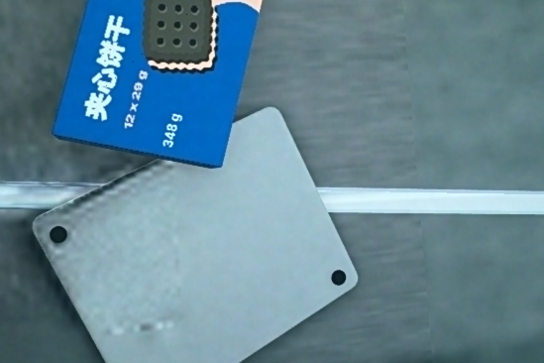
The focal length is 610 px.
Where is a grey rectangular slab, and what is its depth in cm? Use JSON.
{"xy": [218, 271], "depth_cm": 56.1}
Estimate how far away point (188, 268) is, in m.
0.555
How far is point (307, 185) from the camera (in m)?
0.578
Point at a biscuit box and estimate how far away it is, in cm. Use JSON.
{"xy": [138, 26], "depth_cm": 49.7}
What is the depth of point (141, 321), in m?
0.547
